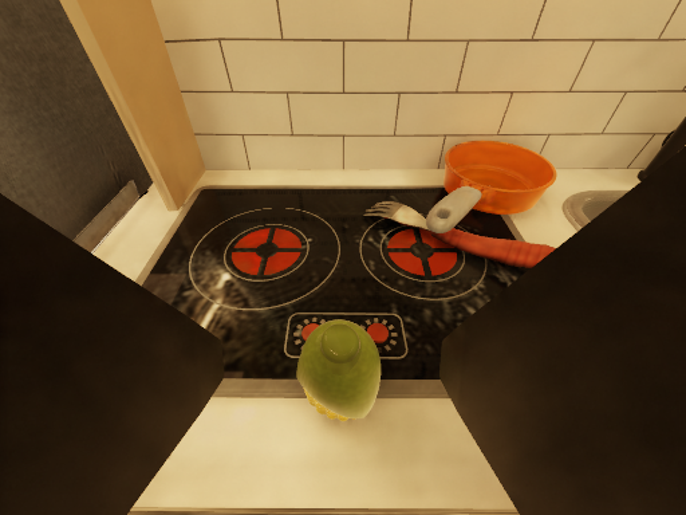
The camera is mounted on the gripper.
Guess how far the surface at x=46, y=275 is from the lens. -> It's 4 centimeters away.
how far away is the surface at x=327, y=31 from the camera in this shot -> Approximately 23 centimeters.
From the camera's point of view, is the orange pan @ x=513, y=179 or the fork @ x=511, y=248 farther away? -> The orange pan sits farther back.
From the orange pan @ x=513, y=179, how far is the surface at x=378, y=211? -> ~15 centimeters
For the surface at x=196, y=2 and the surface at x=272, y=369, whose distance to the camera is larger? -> The farther one is the surface at x=196, y=2.
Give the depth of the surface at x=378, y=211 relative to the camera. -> I'd say 24 centimeters.
